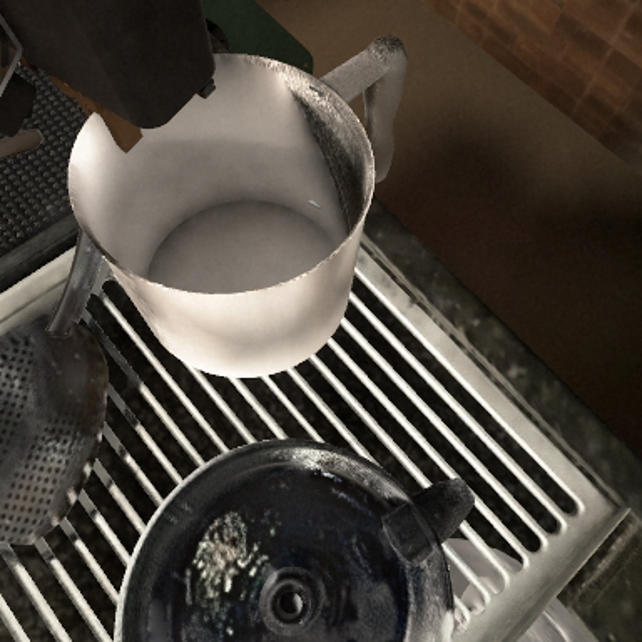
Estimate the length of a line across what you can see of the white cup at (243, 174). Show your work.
True span ≈ 18.3 cm
Opposite edges: (230, 53), (265, 376)
Span in pixels = √((265 − 230)² + (376 − 53)²) = 325 px
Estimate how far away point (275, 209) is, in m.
0.41
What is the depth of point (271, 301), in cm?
25.6
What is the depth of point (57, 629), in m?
0.32
